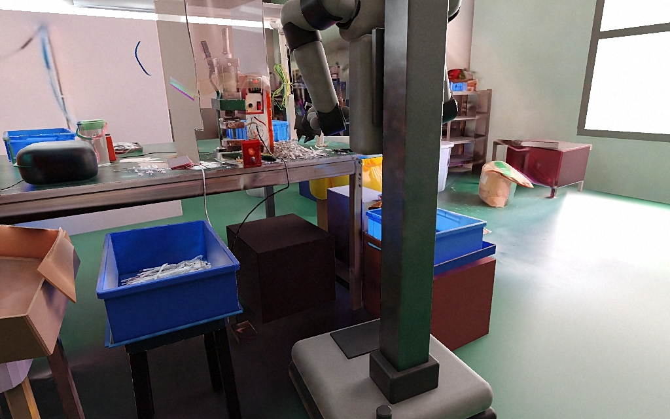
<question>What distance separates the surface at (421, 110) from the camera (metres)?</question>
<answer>0.869 m</answer>
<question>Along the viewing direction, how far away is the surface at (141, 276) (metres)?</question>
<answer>1.119 m</answer>
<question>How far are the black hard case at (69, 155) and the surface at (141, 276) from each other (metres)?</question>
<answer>0.431 m</answer>
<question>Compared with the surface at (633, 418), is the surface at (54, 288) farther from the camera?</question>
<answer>No</answer>
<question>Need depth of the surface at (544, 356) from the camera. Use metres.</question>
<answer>1.521 m</answer>
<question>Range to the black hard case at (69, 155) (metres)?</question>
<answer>1.173 m</answer>
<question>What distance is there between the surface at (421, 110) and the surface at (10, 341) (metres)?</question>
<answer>0.898 m</answer>
